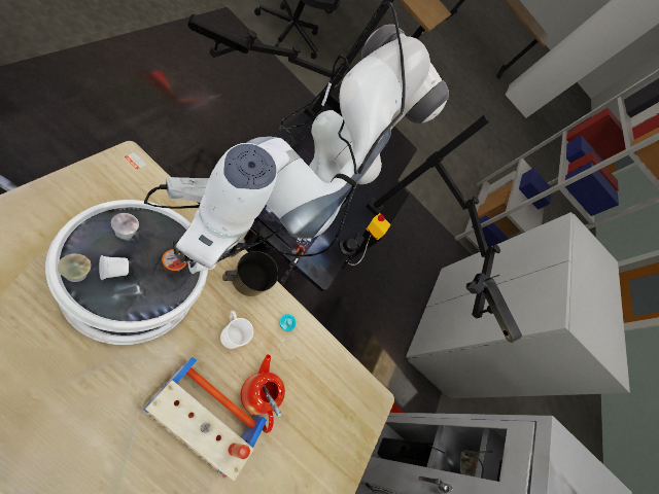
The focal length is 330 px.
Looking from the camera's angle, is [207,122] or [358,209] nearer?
[358,209]

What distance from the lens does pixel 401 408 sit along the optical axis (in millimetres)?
2091

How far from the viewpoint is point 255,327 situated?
3.244ft

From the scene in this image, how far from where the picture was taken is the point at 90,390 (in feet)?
2.417

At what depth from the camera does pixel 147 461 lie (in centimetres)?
74.0

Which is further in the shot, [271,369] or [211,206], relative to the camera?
[271,369]

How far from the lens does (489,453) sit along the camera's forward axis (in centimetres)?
130.0

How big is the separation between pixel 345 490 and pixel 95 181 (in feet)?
3.683

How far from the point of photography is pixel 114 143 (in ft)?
5.991

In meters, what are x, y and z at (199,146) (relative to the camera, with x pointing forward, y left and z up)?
(2.091, 0.831, 0.640)

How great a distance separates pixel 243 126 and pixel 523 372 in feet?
7.600

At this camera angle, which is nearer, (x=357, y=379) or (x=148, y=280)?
(x=148, y=280)

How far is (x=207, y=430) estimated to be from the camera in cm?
71.3

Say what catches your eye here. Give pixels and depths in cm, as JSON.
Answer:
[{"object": "black pot", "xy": [253, 271], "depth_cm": 105.2}, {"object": "red teapot", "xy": [248, 399], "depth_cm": 84.2}, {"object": "white mug", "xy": [239, 326], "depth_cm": 94.6}]

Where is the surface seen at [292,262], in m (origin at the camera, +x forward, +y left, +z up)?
(1.191, 0.133, -0.058)

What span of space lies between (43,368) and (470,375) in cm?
200.5

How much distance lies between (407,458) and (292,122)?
5.667 ft

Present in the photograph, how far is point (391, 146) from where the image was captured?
1.872m
